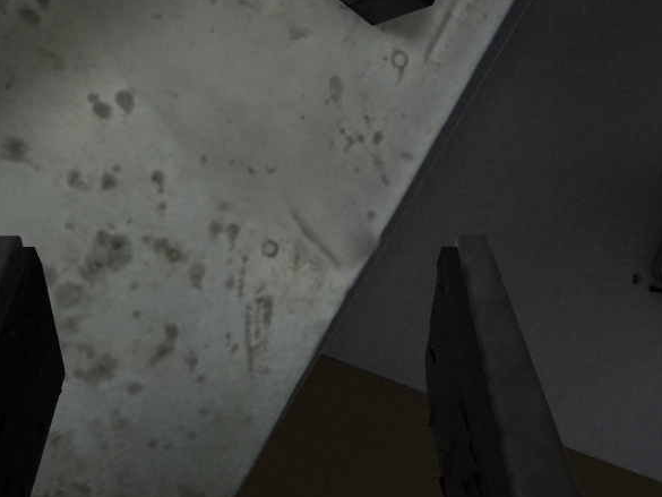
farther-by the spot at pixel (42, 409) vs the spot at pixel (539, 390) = 2.2 centimeters
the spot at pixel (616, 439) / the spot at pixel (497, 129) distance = 33.6 centimeters
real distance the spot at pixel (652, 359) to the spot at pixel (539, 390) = 86.2 centimeters
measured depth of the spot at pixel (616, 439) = 88.9 centimeters
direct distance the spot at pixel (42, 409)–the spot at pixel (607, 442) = 84.7 centimeters
